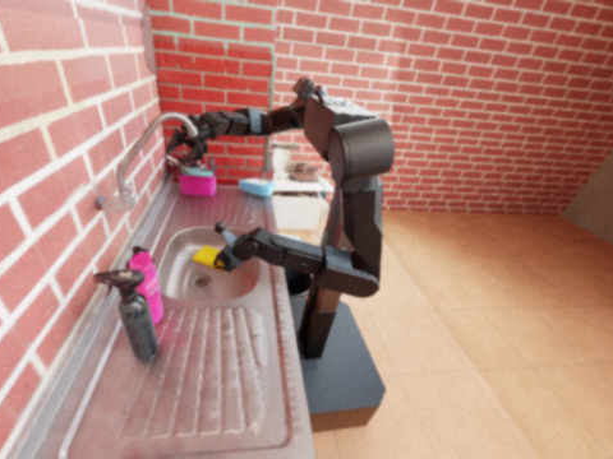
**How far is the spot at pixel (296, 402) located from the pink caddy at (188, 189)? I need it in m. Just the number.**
1.036

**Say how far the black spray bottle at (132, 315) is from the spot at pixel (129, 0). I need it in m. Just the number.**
1.009

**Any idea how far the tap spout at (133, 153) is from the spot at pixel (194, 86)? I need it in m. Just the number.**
0.715

